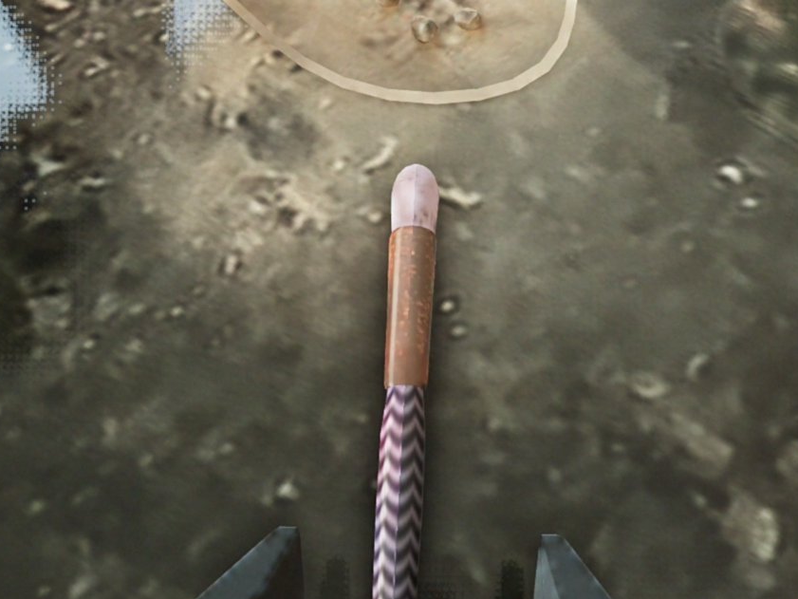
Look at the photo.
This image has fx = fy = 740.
1. Gripper vs pixel column 309, row 10 in the camera picture: move up or move down to point straight at it?
Up.
2. Give me the in-plane correction for aiming the gripper at pixel column 457, row 20. I need it in cm. Round it.
Right: 0 centimeters and up: 6 centimeters.
3. Teleop check: in the wrist view, should I jog up or down to line up with pixel column 419, row 378, and how far? I need it in cm. Round it.
Up: 1 centimeter.
4. Which side would I find pixel column 309, row 10 on relative to my fingers, left or right?
Left.
5. Tell me the gap between the fingertips and the brush at column 395, row 502. I need it in cm. Round it.
~2 centimeters.
6. Estimate the distance from the camera to pixel column 457, row 20. I need it in cm. Round it.
~17 centimeters.
